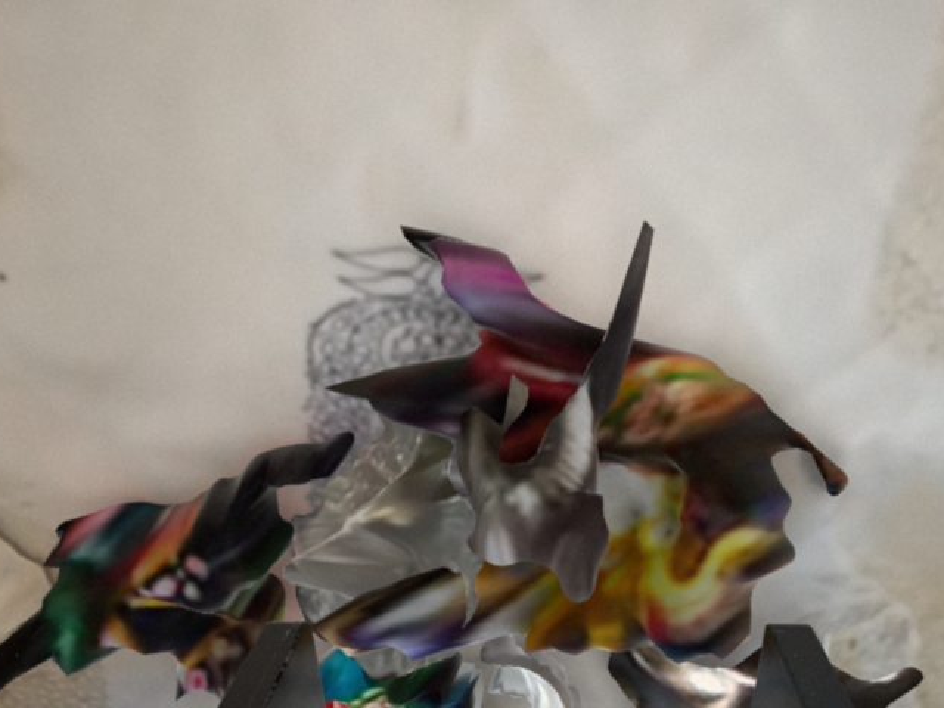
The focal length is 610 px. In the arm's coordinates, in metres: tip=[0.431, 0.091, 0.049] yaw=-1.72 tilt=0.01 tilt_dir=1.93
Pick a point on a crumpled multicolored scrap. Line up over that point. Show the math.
Crumpled multicolored scrap: pixel (188, 584)
Where the gripper would land: (540, 515)
Error right in the picture: about -0.105 m
Error up in the picture: about -0.043 m
Picture right, in the arm's axes = (cos(yaw), sin(yaw)) = (cos(-1.72), sin(-1.72)) = (-0.149, -0.989)
Picture up, in the arm's axes = (-sin(yaw), cos(yaw)) = (0.989, -0.149)
Move = error right * picture right + error up * picture up = -0.105 * (-0.149, -0.989) + (-0.043) * (0.989, -0.149) = (-0.027, 0.110) m
Goal = tip + move = (0.431, 0.091) + (-0.027, 0.110) = (0.404, 0.201) m
Length of the move = sqrt((-0.027)^2 + 0.110^2) = 0.113 m
Already lined up (within 0.02 m)? 0.113 >= 0.02, so no
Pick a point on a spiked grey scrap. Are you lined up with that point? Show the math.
Spiked grey scrap: pixel (556, 487)
Where the gripper would land: (540, 515)
Error right in the picture: about 0.004 m
Error up in the picture: about 0.008 m
Picture right, in the arm's axes = (cos(yaw), sin(yaw)) = (cos(-1.72), sin(-1.72)) = (-0.149, -0.989)
Picture up, in the arm's axes = (-sin(yaw), cos(yaw)) = (0.989, -0.149)
Move = error right * picture right + error up * picture up = 0.004 * (-0.149, -0.989) + 0.008 * (0.989, -0.149) = (0.007, -0.005) m
Goal = tip + move = (0.431, 0.091) + (0.007, -0.005) = (0.438, 0.086) m
Length of the move = sqrt(0.007^2 + (-0.005)^2) = 0.009 m
Lined up (within 0.02 m)? 0.009 < 0.02, so yes
